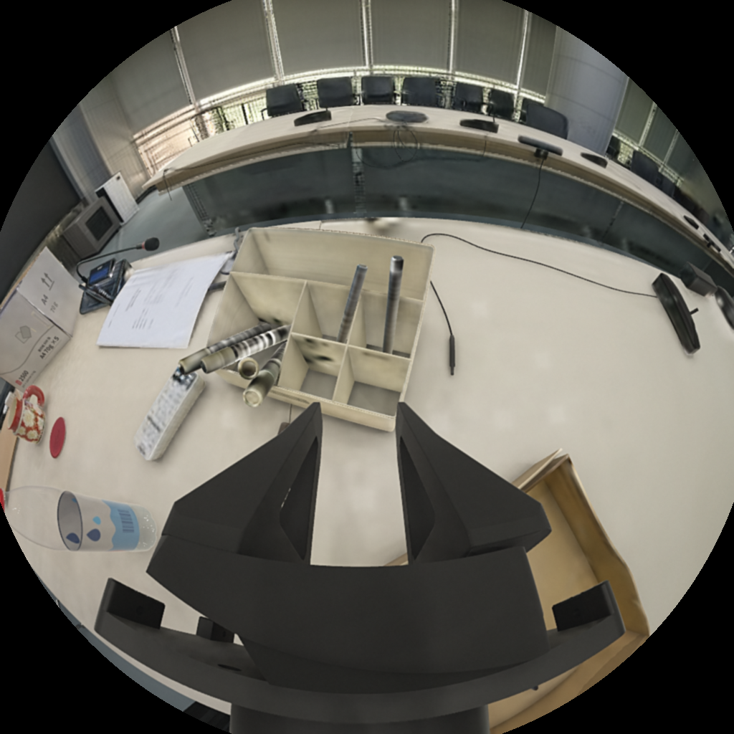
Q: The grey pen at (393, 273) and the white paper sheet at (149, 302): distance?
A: 47.5 centimetres
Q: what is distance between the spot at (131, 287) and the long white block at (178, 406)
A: 38.8 centimetres
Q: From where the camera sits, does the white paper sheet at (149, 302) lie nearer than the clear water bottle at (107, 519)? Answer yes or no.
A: no
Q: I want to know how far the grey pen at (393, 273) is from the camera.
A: 21.3 centimetres
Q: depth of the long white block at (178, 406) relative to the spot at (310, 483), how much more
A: 18.4 centimetres
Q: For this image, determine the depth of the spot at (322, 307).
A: 29.0 centimetres
